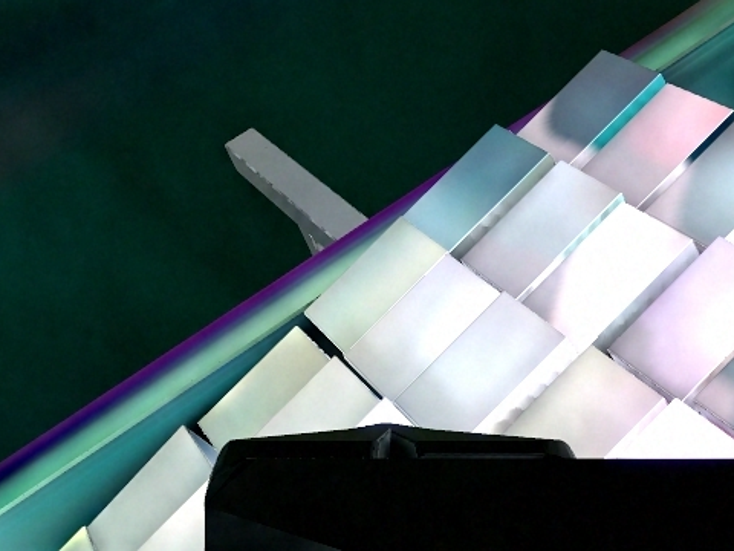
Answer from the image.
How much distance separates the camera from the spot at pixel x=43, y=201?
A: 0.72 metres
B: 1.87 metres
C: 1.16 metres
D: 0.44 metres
C: 1.16 metres

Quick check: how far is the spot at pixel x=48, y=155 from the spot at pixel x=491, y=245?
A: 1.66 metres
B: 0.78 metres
B: 0.78 metres

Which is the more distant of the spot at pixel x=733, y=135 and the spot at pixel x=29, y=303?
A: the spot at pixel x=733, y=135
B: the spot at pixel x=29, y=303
B: the spot at pixel x=29, y=303

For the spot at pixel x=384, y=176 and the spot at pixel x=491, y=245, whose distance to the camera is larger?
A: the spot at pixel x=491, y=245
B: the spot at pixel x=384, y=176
B: the spot at pixel x=384, y=176

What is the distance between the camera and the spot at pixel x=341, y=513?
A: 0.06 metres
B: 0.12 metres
B: 0.12 metres

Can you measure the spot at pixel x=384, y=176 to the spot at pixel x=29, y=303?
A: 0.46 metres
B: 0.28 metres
A: 0.46 metres

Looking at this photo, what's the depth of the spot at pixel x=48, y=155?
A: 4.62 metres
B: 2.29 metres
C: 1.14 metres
C: 1.14 metres

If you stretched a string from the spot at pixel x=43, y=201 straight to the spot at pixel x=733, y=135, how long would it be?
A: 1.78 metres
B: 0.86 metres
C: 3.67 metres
B: 0.86 metres

